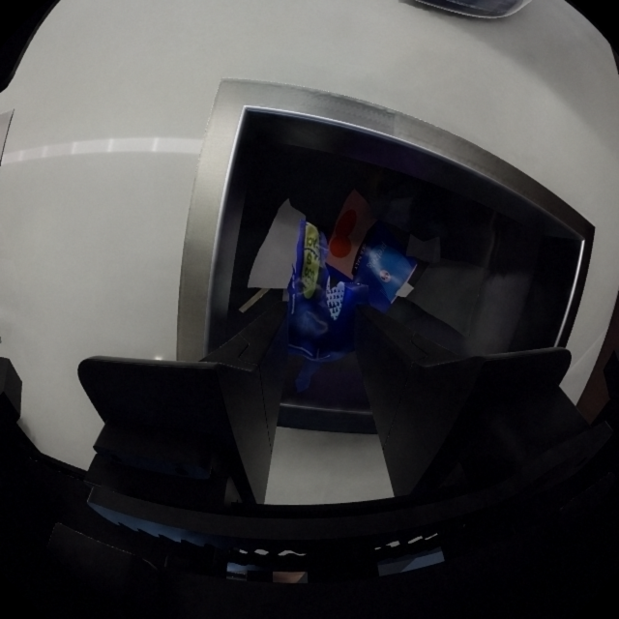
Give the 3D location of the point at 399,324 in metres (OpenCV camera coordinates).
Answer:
(0.028, 0.005, 0.084)

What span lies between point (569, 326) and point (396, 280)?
0.861 feet

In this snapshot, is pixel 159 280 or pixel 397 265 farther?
pixel 397 265

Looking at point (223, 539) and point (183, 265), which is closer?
point (223, 539)

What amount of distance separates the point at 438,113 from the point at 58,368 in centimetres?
29.3

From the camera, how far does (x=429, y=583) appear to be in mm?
13

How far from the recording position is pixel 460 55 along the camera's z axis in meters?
0.10

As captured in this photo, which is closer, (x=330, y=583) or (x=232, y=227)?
(x=330, y=583)

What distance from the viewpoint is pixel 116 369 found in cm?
3.6

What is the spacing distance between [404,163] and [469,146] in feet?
0.14

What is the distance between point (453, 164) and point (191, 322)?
16.4cm

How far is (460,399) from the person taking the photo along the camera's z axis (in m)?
0.04

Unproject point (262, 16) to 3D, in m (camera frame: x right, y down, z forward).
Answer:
(-0.026, -0.162, 0.092)

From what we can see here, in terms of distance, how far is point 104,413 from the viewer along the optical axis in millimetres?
41

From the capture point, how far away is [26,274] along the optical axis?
119 mm

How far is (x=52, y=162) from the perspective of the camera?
0.335 feet

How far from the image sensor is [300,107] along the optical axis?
0.363ft
